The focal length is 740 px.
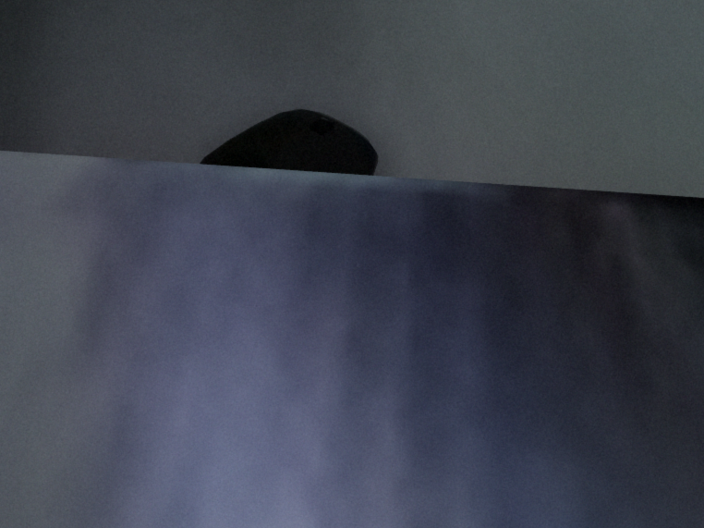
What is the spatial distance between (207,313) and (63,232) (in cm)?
3.1

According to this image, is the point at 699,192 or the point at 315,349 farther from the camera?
the point at 699,192

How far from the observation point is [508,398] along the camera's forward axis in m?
0.12

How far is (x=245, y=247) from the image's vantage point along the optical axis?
0.13 m

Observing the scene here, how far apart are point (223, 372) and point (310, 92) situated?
259 mm

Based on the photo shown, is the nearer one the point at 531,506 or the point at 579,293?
the point at 531,506

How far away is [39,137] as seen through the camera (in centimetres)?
32.2

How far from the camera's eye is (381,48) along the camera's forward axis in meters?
0.38

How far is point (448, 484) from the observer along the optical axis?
0.11m

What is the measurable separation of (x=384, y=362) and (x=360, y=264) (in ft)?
0.06

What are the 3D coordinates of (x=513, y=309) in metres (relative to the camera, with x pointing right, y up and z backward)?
(0.027, -0.008, -0.125)

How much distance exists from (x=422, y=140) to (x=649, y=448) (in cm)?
24.8

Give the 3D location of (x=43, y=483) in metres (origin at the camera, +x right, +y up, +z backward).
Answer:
(-0.044, -0.031, -0.105)

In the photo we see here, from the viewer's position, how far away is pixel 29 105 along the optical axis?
0.33 m

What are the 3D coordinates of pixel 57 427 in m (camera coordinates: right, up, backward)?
(-0.044, -0.024, -0.110)

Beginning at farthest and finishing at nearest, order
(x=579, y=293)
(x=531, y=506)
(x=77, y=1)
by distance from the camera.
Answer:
(x=77, y=1)
(x=579, y=293)
(x=531, y=506)

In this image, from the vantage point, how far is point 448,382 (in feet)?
0.38

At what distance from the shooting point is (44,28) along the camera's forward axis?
361mm

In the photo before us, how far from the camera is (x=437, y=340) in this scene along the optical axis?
0.396 ft

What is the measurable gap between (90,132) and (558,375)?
0.27 m

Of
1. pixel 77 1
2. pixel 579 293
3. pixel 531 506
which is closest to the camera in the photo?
pixel 531 506

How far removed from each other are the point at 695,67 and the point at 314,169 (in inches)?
9.31

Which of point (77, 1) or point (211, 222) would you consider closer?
point (211, 222)
